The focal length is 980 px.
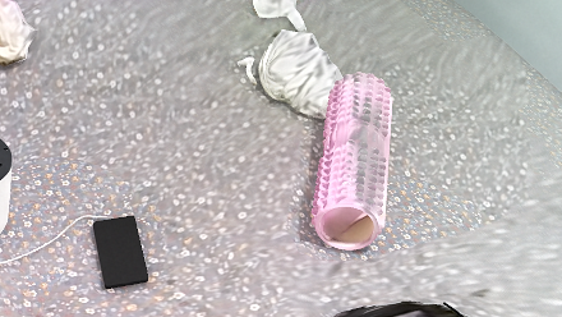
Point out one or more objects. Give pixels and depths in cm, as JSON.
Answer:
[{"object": "cream crumpled cloth", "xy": [4, 14], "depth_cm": 184.3}, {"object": "pink foam roller", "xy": [348, 174], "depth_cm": 165.0}, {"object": "black phone", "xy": [116, 237], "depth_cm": 159.1}, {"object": "white crumpled cloth", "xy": [305, 79], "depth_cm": 198.2}]

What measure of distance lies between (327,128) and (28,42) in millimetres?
594

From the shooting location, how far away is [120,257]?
1552mm

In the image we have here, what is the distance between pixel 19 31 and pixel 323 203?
67.4 centimetres

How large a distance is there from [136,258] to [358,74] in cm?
60.1

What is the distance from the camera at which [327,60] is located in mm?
2039

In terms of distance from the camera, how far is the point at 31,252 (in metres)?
1.535

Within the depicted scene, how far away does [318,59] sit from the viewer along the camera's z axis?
2034mm

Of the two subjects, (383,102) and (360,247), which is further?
(383,102)

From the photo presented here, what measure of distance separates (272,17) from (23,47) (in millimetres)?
616

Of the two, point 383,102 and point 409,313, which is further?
point 383,102

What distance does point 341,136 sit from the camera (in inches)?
68.74

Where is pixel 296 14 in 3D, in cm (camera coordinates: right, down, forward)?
(3.6, -32.5, 221.6)

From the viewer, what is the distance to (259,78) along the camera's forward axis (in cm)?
201.3

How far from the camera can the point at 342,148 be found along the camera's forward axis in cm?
172.3

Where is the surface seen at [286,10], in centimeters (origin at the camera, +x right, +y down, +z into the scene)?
(1.3, -33.5, 222.6)

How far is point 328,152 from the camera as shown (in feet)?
5.712

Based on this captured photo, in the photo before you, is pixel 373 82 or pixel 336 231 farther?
pixel 373 82
